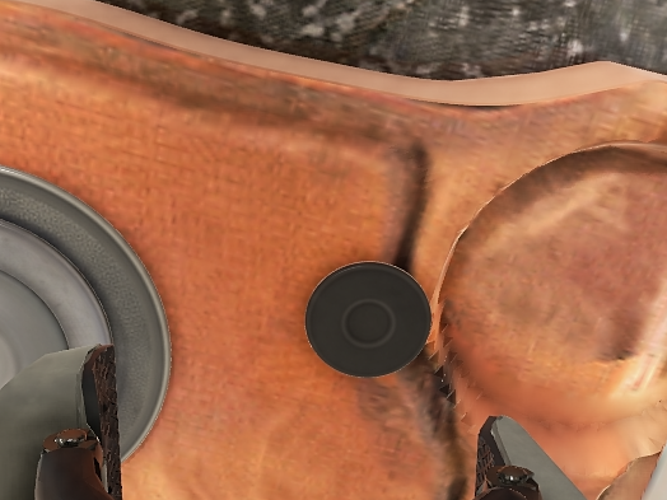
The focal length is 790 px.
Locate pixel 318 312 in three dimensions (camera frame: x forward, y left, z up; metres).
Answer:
(0.277, 0.005, -0.022)

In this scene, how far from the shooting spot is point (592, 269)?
0.986 feet

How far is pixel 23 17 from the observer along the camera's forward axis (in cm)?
24.5

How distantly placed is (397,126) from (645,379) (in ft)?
0.493

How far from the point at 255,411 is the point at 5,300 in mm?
97

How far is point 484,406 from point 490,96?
123 millimetres

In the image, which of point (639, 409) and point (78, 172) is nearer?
point (78, 172)

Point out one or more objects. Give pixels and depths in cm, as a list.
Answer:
- medium grey burner cap (8, 246): 26.2 cm

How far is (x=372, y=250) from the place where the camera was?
0.896 ft

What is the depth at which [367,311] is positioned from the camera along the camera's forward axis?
27.8 cm

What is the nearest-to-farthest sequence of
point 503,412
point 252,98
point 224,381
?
point 252,98 < point 224,381 < point 503,412

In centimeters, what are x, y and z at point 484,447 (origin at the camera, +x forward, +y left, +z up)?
(16.5, -3.1, -4.1)

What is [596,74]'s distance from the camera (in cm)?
27.8

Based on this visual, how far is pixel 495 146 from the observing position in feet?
0.857

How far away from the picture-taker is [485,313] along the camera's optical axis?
1.005 ft

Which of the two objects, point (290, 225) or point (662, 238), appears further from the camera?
point (662, 238)

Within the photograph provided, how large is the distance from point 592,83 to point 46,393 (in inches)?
7.99

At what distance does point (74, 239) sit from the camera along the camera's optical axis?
0.266 m
